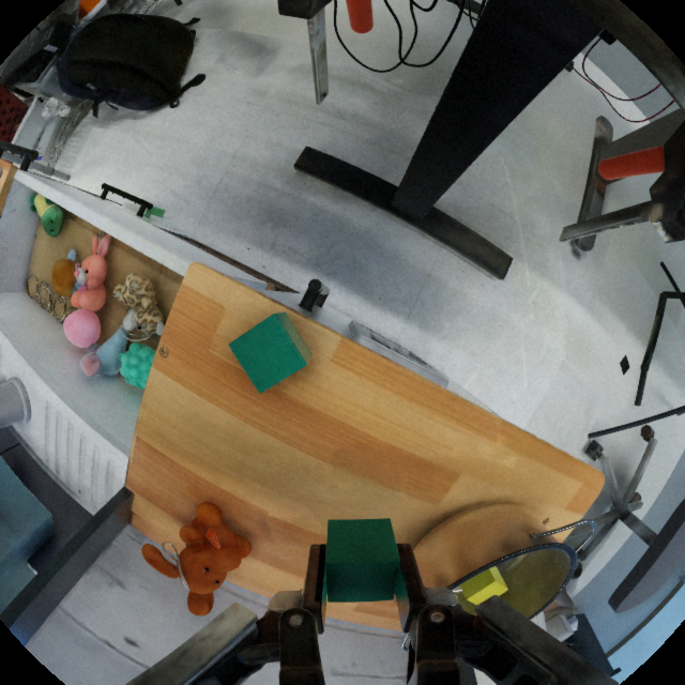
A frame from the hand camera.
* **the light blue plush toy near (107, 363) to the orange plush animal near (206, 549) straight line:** 0.217 meters.
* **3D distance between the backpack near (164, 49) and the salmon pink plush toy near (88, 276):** 0.836 meters.
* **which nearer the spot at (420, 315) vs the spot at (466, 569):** The spot at (466, 569).
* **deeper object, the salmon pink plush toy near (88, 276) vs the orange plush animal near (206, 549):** The salmon pink plush toy.
